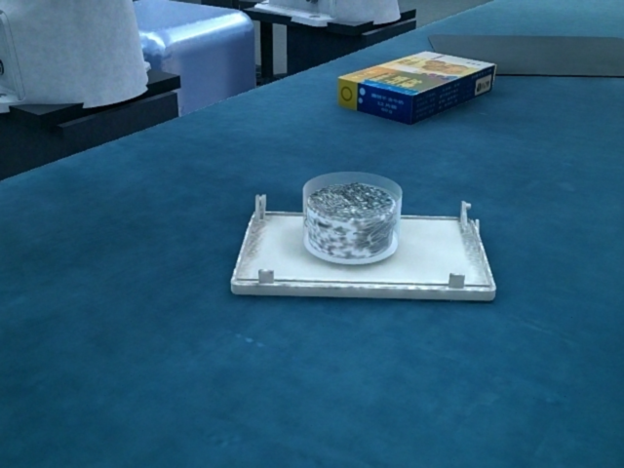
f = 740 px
### Depth of the colourful box at <433, 91> from the viewer?
roughly 67.0 cm

### Does the gap between the lens and the clear container at <325, 234> exceed 55 cm?
no

### Give the 3D distance separating the colourful box at <433, 91> and the spot at pixel <329, 326>.
roughly 36.0 cm

### What depth would a depth sensor at the camera report for the spot at pixel <64, 418>?
roughly 31.0 cm

